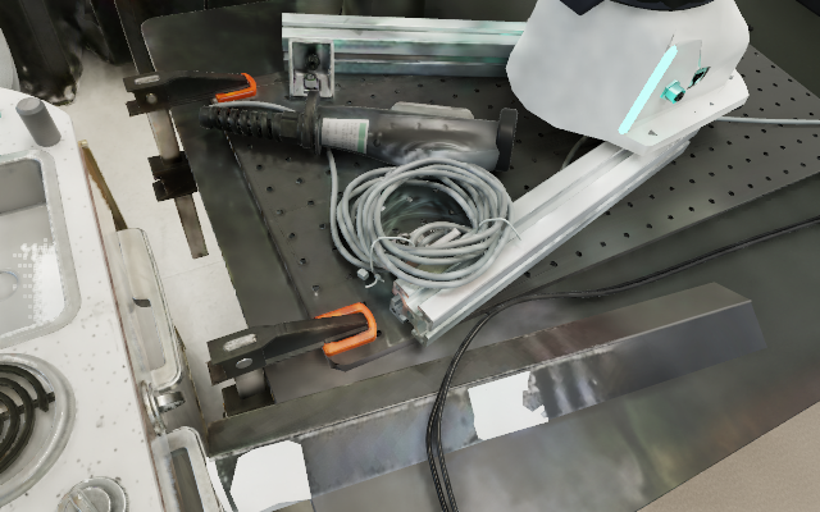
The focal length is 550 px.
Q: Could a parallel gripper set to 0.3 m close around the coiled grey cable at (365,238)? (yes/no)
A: yes
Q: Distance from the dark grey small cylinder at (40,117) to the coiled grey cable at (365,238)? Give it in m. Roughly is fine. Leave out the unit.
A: 0.46
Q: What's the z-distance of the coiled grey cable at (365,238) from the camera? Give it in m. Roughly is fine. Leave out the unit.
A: 0.39
